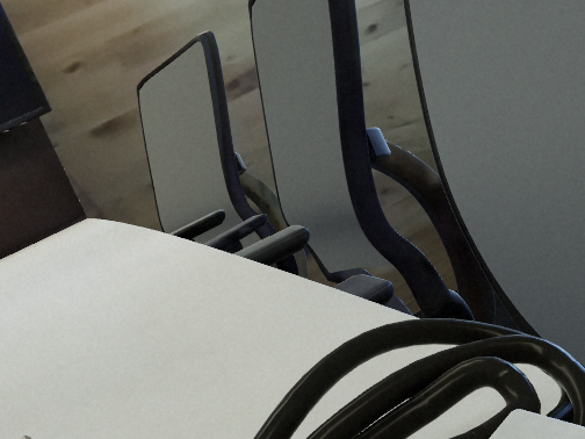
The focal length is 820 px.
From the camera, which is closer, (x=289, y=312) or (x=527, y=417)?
(x=527, y=417)

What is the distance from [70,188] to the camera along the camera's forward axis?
2107 mm

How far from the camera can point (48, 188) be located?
6.856 feet

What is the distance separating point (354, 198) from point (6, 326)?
443 millimetres

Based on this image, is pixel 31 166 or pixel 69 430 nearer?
pixel 69 430

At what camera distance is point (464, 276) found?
1.231 meters

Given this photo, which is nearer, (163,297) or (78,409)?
(78,409)

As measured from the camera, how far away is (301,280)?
37.9 cm

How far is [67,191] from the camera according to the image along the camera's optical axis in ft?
6.908

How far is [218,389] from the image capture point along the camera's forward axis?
27.7 cm

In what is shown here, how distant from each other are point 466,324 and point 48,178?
204.6 cm

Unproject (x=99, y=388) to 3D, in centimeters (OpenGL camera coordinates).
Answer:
(-8.2, -7.2, -34.8)

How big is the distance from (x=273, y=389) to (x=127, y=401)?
0.269ft

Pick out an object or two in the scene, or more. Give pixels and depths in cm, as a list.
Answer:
- chair (307, 20): 119.0 cm

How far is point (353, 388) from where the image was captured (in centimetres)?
22.8

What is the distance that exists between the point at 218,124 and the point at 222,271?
4.054 ft

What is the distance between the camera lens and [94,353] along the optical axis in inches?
16.60

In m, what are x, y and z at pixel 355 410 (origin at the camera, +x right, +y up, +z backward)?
(0.010, -0.031, -0.135)
